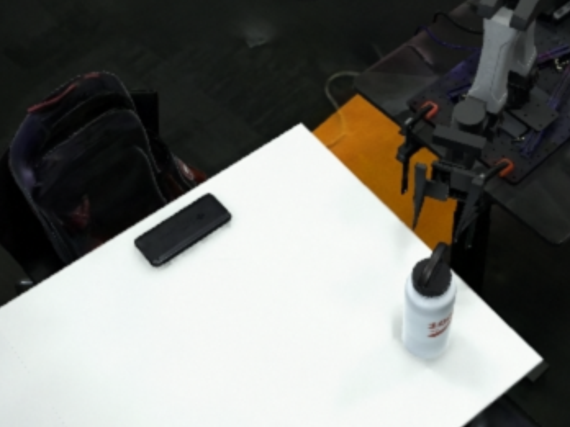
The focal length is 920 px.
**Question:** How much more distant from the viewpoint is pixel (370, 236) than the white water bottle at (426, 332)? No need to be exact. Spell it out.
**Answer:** twenty-six centimetres

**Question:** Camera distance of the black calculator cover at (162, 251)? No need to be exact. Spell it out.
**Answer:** one hundred ninety centimetres

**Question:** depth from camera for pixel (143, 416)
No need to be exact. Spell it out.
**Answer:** one hundred seventy-two centimetres

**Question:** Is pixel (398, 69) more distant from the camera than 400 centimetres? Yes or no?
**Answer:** no

